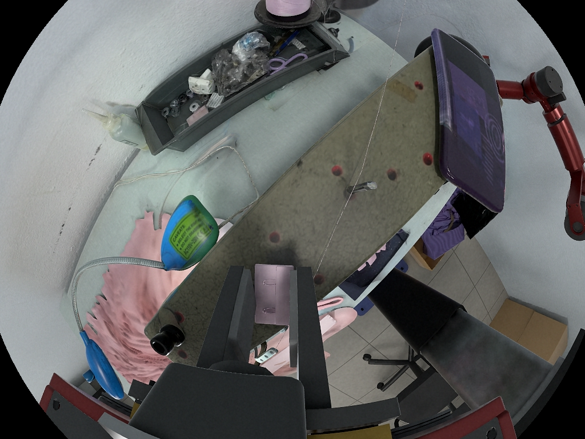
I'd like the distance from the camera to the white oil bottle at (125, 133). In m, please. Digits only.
0.290
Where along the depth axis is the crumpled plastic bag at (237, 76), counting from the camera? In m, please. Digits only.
0.343
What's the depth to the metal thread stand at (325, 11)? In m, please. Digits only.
0.283
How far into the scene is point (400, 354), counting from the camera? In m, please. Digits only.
1.197
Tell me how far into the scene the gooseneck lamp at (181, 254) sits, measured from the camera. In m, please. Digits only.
0.156
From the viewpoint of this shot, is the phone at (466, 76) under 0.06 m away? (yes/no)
No.
